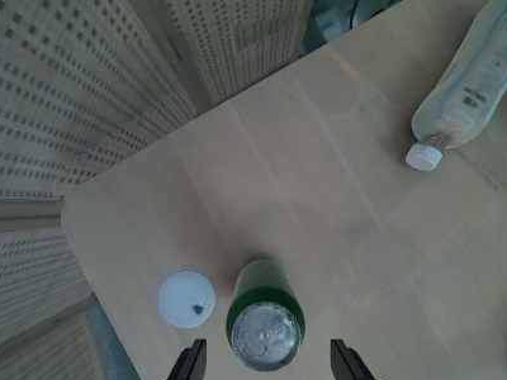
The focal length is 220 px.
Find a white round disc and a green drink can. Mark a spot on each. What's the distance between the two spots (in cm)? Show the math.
White round disc: pixel (194, 303), depth ≈ 27.7 cm
Green drink can: pixel (275, 323), depth ≈ 16.9 cm
Gap in the image plane ≈ 9.9 cm
Depth gap = 27.7 - 16.9 = 10.8 cm
Distance = √(gap in the image plane² + depth gap²) = √(9.9² + 10.8²) = 14.7 cm
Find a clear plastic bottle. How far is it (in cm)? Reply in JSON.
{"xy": [486, 46], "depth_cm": 22.8}
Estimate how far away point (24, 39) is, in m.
0.298
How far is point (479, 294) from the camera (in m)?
0.280
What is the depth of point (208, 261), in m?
0.280
